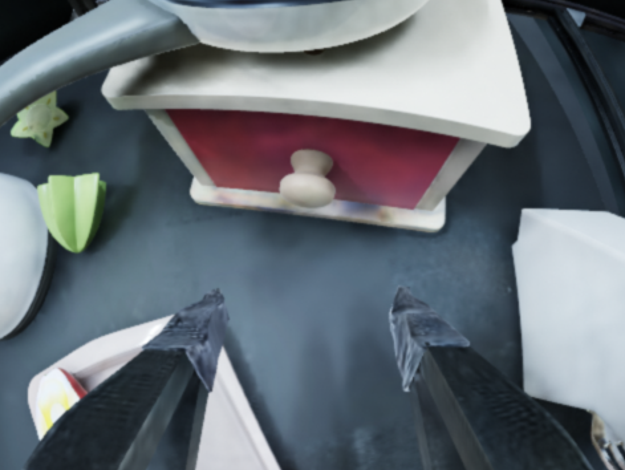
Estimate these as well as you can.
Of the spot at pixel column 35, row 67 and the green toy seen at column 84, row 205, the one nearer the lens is the spot at pixel column 35, row 67.
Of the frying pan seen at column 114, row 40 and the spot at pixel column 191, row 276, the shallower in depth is the frying pan seen at column 114, row 40.
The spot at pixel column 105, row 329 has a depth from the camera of 19 centimeters.
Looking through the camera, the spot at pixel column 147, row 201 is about 22 centimeters away.
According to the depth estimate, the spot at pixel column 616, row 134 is 21 centimeters from the camera.
